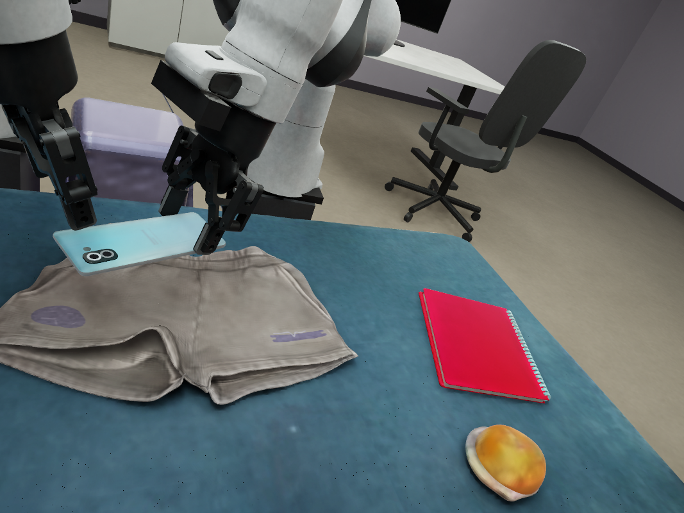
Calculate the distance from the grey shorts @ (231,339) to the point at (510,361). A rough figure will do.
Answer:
~42 centimeters.
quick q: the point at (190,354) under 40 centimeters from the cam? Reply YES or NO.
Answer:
NO.
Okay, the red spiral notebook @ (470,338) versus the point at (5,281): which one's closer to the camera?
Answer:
The point at (5,281).
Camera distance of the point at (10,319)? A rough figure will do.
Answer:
~53 centimeters.
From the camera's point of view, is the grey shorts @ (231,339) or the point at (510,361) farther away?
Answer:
The point at (510,361).
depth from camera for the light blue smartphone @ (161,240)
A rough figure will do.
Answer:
~55 centimeters.
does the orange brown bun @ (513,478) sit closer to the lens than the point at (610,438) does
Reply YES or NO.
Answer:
YES.
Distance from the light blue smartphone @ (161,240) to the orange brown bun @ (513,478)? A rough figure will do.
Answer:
~47 centimeters.
